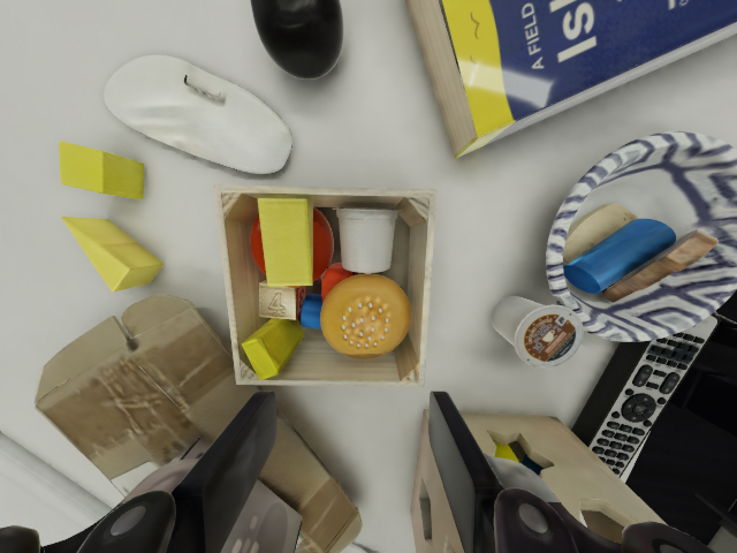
camera distance: the small yellow block at (263, 345) less than the spot at (373, 455)? Return a boolean.

True

camera distance: the blue block at (653, 240) less than the spot at (237, 482)? Return a boolean.

False

camera distance: the spot at (493, 92) less than the small cup at (524, 317)? Return a boolean.

True

camera distance: the spot at (654, 393) less than the orange round toy at (375, 304)? Return a boolean.

False

